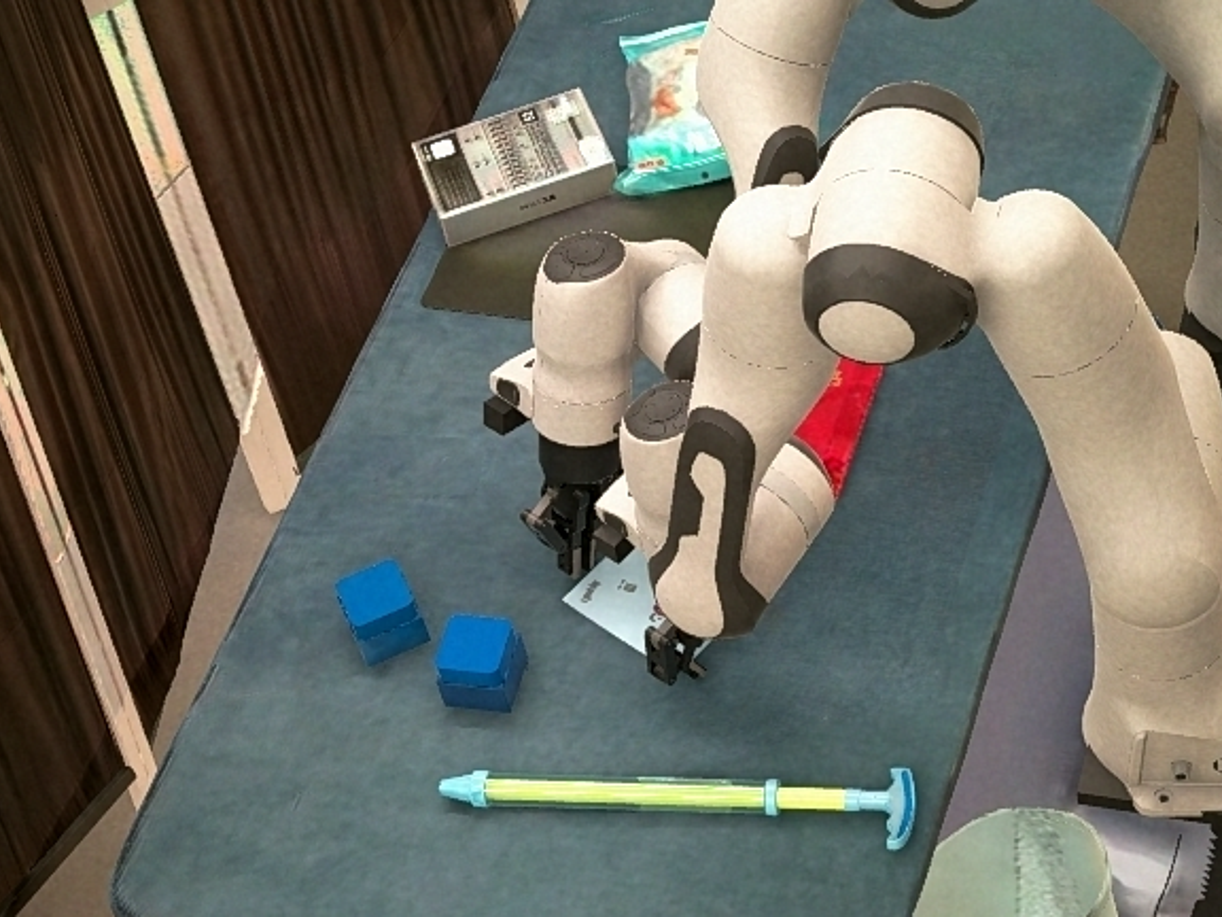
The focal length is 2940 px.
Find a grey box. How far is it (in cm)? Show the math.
Location: (508, 189)
Opposite edges: (428, 195), (604, 138)
Size in the image = √((604 − 428)² + (195 − 138)²) = 185 px
Real size ≈ 19.0 cm
Depth = focal length × real size / size in the image = 2940 × 19.0 / 185 = 301.9 cm
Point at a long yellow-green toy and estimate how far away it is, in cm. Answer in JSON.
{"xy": [696, 799], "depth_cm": 251.6}
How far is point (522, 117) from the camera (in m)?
3.069
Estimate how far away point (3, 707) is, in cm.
303.9
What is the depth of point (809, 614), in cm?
265.1
